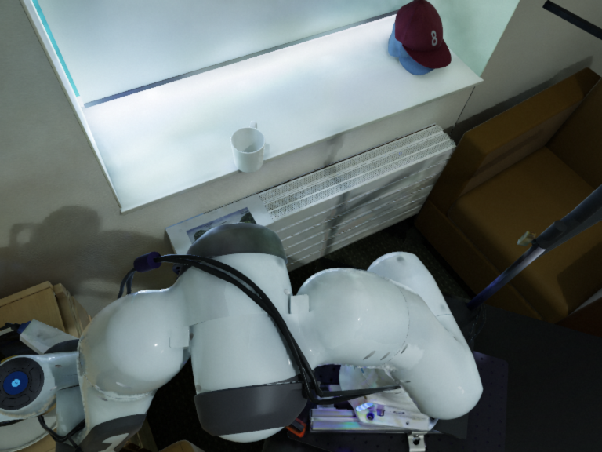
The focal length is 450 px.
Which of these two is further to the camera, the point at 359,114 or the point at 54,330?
the point at 359,114

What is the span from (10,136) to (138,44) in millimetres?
501

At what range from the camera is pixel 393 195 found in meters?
1.67

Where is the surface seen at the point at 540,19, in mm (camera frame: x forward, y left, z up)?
(1442, -774, 668)

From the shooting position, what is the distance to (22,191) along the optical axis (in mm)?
964

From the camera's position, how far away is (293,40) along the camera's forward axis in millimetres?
1483

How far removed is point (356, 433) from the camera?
3.119 ft

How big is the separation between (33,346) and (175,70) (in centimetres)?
88.2

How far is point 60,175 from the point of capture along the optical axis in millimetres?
982

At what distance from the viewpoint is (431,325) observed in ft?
1.82

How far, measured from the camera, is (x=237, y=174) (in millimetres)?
1302

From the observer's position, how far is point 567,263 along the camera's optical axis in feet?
5.21

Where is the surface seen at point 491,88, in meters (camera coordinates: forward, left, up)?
(1.652, -0.707, 0.510)

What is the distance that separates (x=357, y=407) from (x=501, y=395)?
1.169ft

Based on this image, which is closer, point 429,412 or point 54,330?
point 429,412

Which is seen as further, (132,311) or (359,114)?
(359,114)

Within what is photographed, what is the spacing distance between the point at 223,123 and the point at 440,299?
913 millimetres

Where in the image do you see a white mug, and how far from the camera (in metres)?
[246, 138], 1.237 metres
